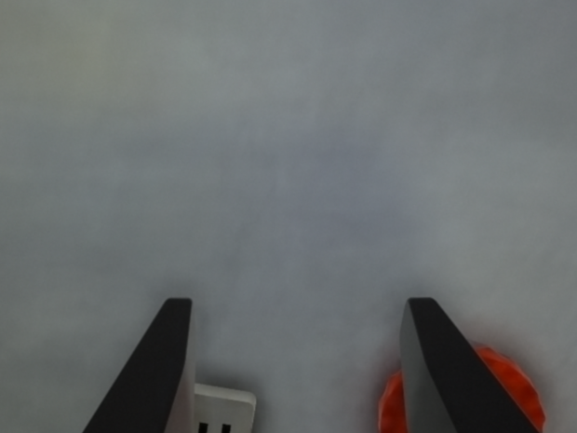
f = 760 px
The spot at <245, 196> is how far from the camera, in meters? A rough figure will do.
0.15 meters
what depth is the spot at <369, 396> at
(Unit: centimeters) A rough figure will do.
16 centimeters
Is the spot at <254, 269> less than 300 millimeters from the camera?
Yes
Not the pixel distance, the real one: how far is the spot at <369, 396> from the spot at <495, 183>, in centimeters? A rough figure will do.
5 centimeters
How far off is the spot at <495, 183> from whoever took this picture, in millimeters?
144 millimeters
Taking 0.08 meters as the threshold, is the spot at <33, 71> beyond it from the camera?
Yes
